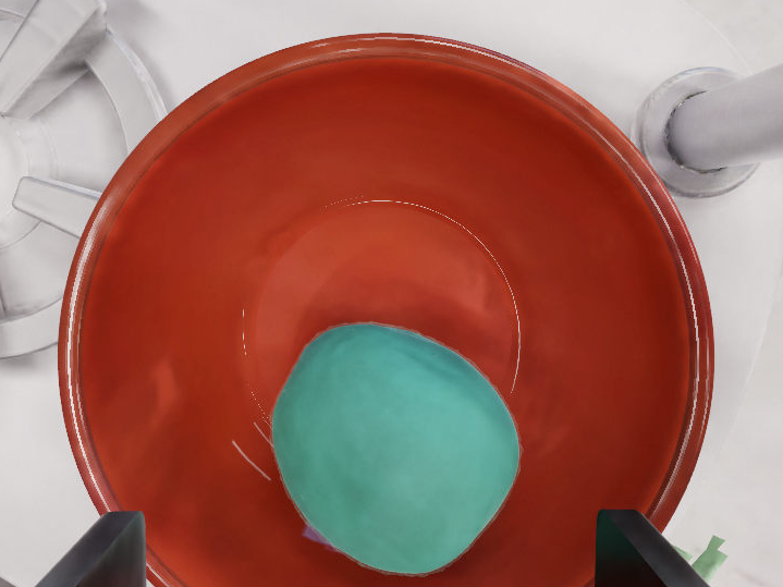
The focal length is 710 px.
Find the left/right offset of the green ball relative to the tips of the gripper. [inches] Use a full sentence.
Measured sideways from the fingers, the position of the green ball is 0.3 inches right.

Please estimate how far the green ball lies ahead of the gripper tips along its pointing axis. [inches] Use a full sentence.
The approach depth from the fingertips to the green ball is about 1.6 inches.

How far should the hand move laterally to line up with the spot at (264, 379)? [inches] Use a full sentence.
Compared with the fingertips, the spot at (264, 379) sits off to the side by 1.3 inches left.

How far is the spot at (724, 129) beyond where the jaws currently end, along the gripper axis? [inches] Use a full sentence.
Along the gripper's pointing direction, the spot at (724, 129) lies ahead of the fingertips by 3.2 inches.

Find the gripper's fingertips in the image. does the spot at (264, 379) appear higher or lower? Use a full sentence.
The spot at (264, 379) is higher in the image.

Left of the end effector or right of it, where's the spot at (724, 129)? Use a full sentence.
With the gripper as reference, the spot at (724, 129) sits to the right.

